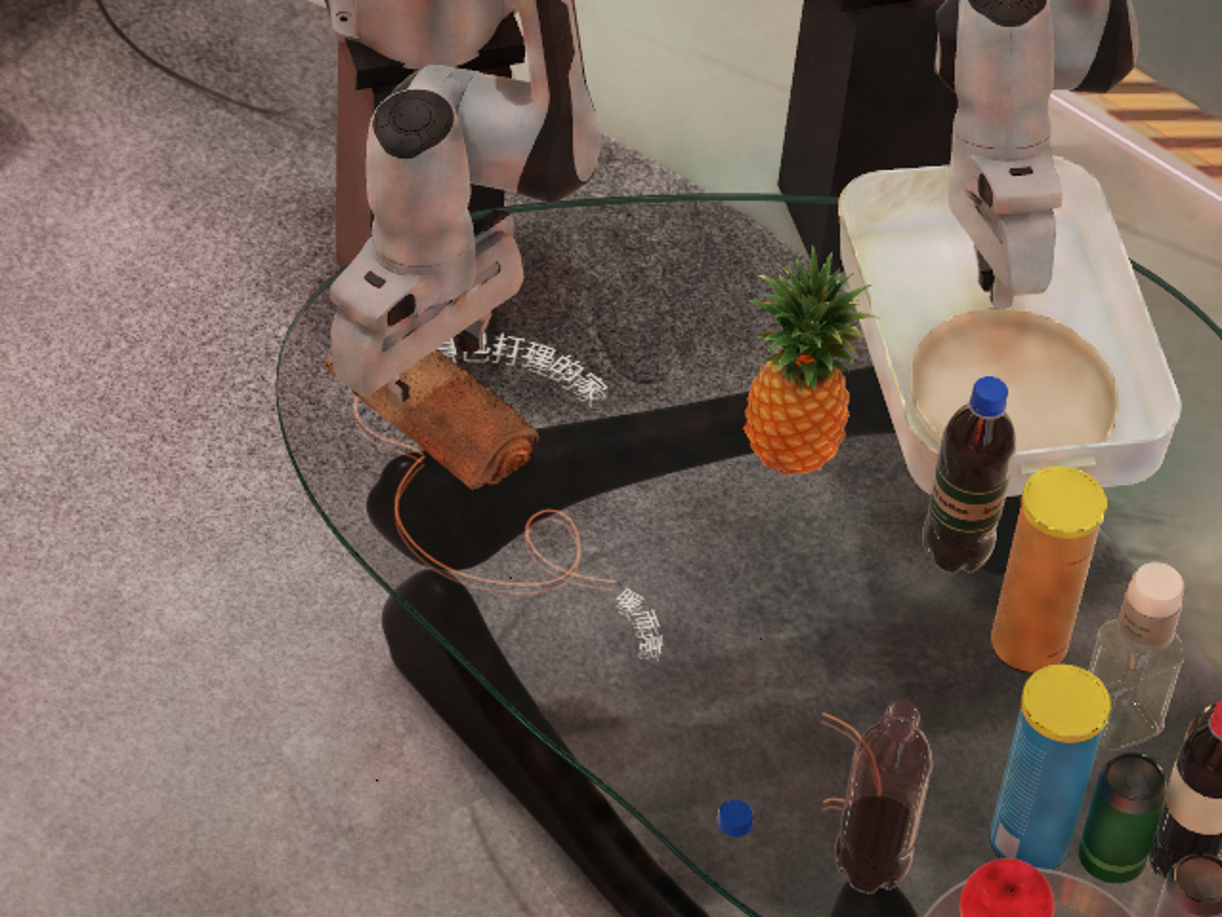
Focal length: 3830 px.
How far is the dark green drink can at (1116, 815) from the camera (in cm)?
311.9
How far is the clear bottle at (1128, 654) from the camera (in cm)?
322.1
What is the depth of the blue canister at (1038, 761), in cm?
310.0
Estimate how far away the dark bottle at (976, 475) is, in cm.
326.1
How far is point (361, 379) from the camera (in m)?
3.31
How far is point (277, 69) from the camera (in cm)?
426.2
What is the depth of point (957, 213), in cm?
353.9
